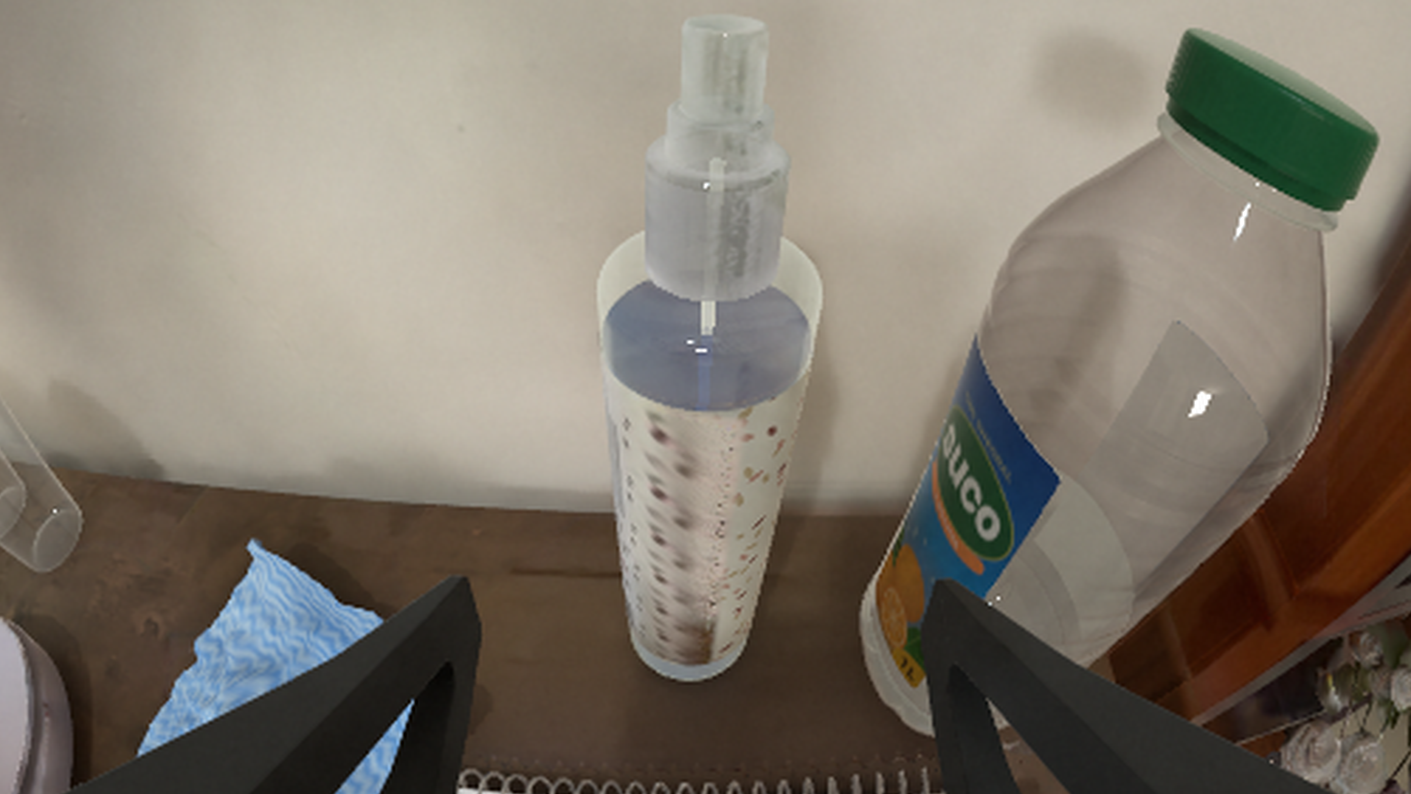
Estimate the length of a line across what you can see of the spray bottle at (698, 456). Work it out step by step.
True size ≈ 4.3 cm
Opposite edges: (608, 453), (791, 461)
Size in the image = √((791 − 608)² + (461 − 453)²) = 183 px
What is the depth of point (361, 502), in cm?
28.9
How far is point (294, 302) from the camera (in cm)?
22.5
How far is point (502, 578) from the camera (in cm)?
26.7
